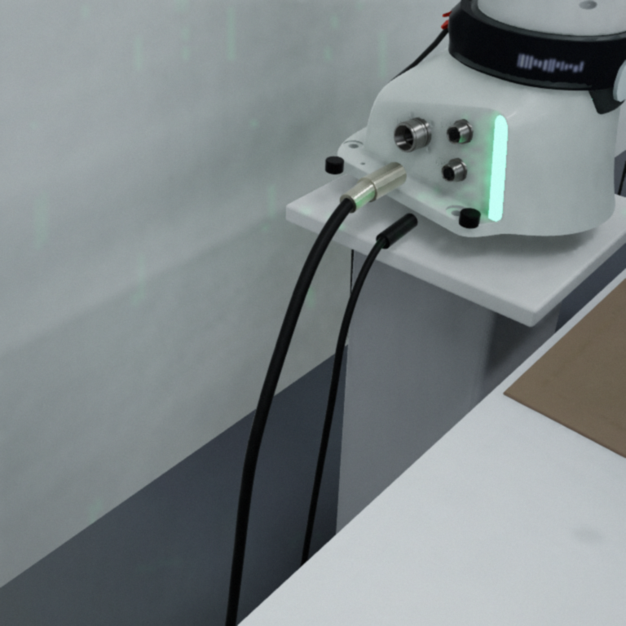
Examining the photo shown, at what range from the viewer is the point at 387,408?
2.607ft

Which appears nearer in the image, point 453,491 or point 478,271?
point 453,491

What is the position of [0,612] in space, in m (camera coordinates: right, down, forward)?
(-0.399, 0.383, 1.109)

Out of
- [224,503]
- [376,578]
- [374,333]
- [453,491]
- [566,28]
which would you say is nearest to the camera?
[376,578]

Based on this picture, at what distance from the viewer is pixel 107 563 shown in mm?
1177

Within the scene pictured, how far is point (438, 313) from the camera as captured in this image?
2.309 ft

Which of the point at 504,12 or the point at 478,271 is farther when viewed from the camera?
the point at 478,271

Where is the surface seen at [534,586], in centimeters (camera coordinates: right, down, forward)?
(6.6, 8.2, 26.0)

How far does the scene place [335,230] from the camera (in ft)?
1.974

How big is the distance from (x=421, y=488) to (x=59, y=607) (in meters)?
0.958

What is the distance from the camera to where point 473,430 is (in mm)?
315

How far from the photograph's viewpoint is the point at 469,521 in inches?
11.02

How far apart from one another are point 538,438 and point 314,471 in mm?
1041

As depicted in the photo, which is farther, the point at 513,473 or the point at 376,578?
the point at 513,473

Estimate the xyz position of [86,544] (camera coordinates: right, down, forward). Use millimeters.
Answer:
(-313, 320, 1203)

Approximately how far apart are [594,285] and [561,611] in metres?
1.626

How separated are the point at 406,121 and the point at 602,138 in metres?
0.140

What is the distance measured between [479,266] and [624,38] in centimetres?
18.2

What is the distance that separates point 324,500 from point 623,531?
1029mm

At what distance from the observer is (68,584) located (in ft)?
3.767

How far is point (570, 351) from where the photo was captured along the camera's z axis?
35.3cm

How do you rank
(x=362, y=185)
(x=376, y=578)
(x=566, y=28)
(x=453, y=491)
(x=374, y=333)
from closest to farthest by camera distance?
(x=376, y=578) → (x=453, y=491) → (x=566, y=28) → (x=362, y=185) → (x=374, y=333)

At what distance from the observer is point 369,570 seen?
0.262 m
